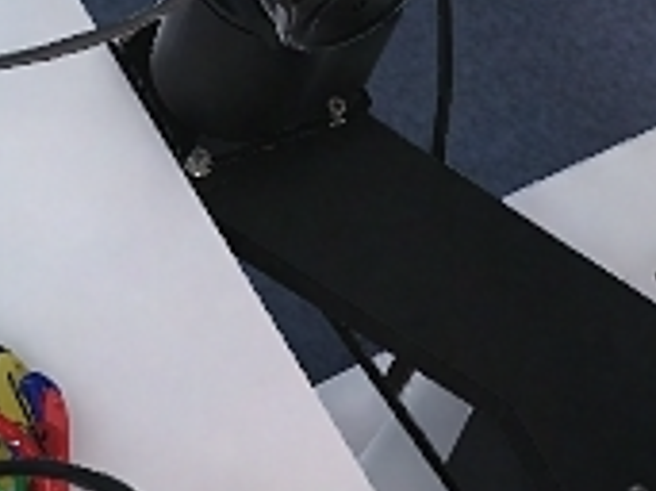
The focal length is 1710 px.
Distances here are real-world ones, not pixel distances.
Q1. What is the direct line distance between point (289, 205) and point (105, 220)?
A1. They're about 8.3 centimetres apart.

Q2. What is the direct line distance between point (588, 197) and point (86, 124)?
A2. They're about 23.8 centimetres apart.

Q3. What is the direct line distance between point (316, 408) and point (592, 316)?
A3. They're about 13.9 centimetres apart.

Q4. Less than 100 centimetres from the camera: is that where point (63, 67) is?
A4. Yes

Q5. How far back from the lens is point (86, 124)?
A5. Roughly 74.0 centimetres from the viewpoint.

